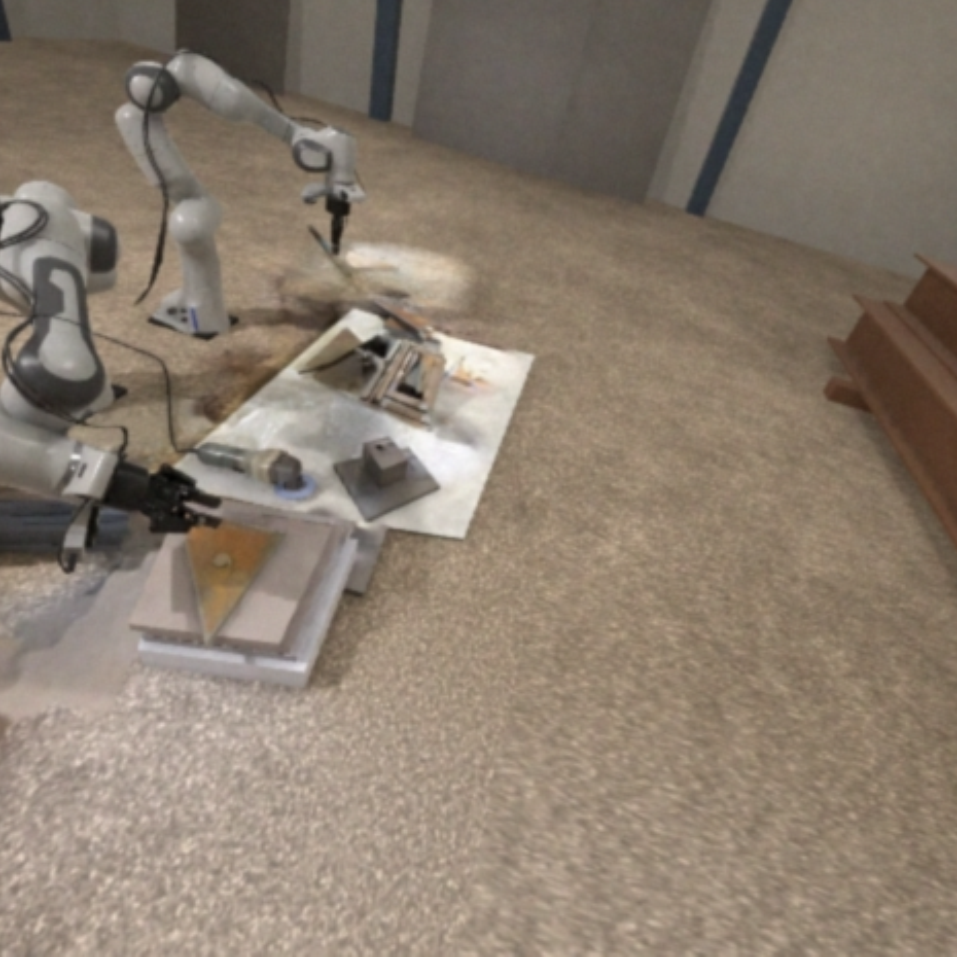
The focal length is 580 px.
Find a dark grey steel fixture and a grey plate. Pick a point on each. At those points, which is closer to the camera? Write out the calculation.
Dark grey steel fixture: at (392, 468), depth ≈ 143.9 cm
Grey plate: at (256, 616), depth ≈ 99.8 cm
Comparison: 99.8 < 143.9
Answer: grey plate
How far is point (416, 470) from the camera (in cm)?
154.4
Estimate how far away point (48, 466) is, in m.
0.79
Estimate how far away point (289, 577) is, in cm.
106.9
